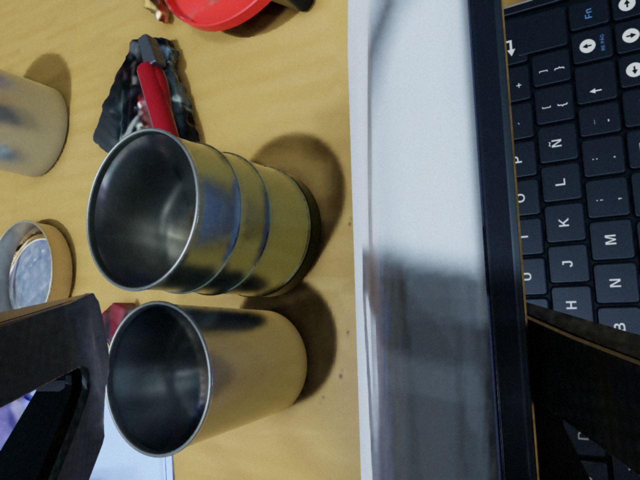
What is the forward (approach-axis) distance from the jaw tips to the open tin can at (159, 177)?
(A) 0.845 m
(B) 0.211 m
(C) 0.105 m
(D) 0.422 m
B

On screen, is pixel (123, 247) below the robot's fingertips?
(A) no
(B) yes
A

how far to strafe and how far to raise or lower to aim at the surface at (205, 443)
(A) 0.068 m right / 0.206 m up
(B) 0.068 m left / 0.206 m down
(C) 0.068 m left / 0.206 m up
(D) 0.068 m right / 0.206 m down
B

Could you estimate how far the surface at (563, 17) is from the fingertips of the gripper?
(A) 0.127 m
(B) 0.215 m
B

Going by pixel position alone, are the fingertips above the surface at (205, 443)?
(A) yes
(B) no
A

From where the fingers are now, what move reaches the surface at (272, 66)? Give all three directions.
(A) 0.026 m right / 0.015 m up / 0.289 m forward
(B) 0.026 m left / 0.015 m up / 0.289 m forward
B

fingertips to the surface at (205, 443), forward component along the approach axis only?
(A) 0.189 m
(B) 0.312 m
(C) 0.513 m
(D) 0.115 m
A

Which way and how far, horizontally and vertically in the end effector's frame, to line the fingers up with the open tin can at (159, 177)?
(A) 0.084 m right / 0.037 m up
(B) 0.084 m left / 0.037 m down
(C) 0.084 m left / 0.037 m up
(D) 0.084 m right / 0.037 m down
B

